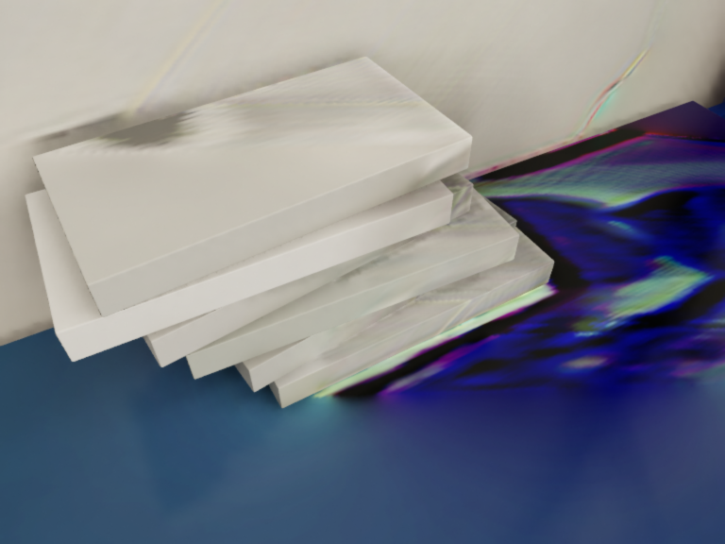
1. Find the distance between the flat white box seen at x=477, y=296 and the camera.
A. 29.3 centimeters
B. 45.5 centimeters
C. 18.9 centimeters
A
2. What's the length of the vector from pixel x=38, y=221 to pixel x=656, y=540?
A. 49.7 centimeters
B. 26.2 centimeters
C. 94.5 centimeters
D. 13.8 centimeters
B
3. distance from camera to pixel x=126, y=359?
A. 13.5 centimeters
B. 9.2 centimeters
C. 28.8 centimeters
D. 19.7 centimeters
C
4. Now find how far the flat white box seen at x=477, y=296 is from pixel x=663, y=436.
A. 9.8 centimeters
B. 6.8 centimeters
C. 3.2 centimeters
D. 4.7 centimeters
A
5. Camera distance of pixel x=38, y=221?
A. 13.4 centimeters
B. 23.4 centimeters
B
